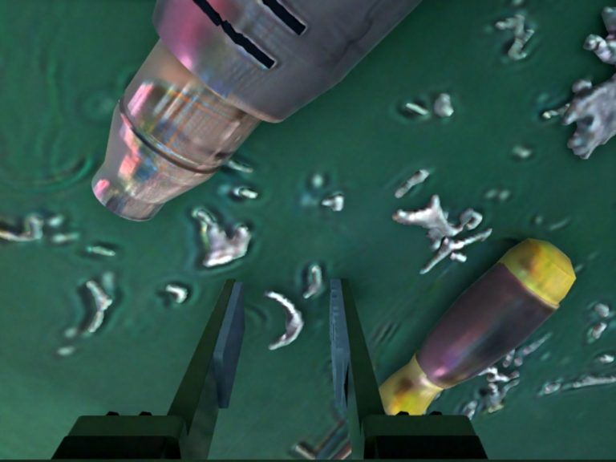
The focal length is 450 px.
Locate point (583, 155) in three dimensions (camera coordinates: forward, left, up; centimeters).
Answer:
(16.6, -10.1, 2.8)

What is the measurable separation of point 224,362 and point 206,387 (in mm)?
14

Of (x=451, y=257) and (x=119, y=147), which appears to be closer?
(x=119, y=147)

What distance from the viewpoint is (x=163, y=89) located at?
0.390 ft

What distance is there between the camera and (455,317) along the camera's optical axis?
179mm

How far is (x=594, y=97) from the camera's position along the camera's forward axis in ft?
0.512

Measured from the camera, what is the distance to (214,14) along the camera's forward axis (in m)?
0.100

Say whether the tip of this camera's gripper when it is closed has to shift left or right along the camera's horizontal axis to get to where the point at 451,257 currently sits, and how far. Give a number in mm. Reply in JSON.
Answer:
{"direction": "right", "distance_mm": 67}

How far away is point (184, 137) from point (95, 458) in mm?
80

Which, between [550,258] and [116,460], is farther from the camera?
[550,258]

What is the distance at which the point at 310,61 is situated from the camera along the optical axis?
0.108 m

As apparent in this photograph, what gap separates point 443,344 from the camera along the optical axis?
0.181 meters

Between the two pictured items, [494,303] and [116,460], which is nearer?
[116,460]

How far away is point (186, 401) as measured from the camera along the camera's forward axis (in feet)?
0.396

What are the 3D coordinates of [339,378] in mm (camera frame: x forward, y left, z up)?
(146, -10, -48)

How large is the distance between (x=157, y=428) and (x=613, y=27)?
0.594 feet

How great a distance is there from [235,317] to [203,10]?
0.336 ft

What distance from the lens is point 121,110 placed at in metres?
0.128

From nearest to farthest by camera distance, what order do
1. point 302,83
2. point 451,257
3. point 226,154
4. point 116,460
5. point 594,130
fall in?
point 116,460 < point 302,83 < point 226,154 < point 594,130 < point 451,257

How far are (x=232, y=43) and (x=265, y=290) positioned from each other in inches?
4.37

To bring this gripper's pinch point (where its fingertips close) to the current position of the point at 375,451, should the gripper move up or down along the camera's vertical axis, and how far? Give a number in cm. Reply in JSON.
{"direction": "down", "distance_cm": 1.9}

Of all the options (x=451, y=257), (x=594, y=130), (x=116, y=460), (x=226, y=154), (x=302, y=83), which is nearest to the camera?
(x=116, y=460)

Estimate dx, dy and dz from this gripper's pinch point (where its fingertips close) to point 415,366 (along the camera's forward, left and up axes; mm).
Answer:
(6, -54, -27)

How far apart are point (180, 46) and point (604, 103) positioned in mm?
141

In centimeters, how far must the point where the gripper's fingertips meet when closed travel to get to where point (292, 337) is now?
2.1

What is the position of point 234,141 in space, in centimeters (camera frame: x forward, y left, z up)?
(13.3, 2.2, 2.6)

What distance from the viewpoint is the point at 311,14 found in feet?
0.325
